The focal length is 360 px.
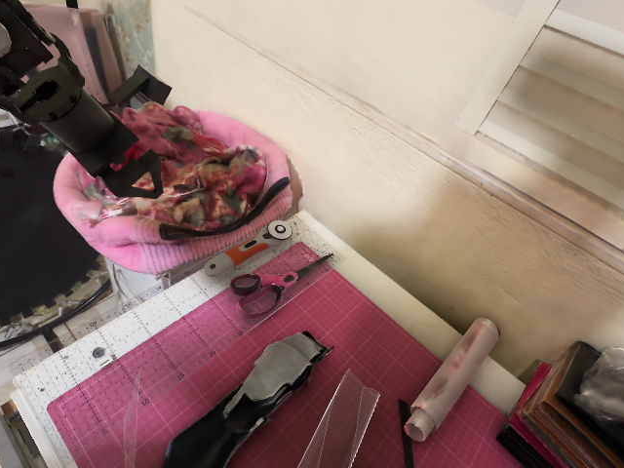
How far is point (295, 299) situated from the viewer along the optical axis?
1.946 ft

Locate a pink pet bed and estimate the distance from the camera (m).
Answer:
(156, 245), 0.613 m

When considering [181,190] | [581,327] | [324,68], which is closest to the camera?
[581,327]

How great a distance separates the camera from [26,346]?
1246 millimetres

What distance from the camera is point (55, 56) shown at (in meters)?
0.918

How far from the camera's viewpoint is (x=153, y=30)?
0.930m

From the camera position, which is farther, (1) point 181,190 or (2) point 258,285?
(1) point 181,190

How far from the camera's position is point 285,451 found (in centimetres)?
43.7

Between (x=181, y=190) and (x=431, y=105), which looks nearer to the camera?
(x=431, y=105)

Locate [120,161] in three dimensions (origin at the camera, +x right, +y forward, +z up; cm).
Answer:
(-27.8, 50.3, 10.5)

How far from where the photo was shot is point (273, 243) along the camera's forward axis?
0.642m

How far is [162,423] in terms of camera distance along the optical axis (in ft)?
1.392

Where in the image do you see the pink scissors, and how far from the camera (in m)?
(283, 284), 0.587 m

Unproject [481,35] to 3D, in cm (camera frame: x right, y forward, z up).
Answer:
(21.3, 46.5, 25.1)

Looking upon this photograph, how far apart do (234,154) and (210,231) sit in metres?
0.205

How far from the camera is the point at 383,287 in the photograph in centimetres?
66.1

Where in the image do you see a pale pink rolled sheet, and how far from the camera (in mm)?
(448, 380), 517 mm

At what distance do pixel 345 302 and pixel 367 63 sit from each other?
0.394 m

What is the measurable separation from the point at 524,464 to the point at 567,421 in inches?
4.22

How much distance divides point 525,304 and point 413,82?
387 mm
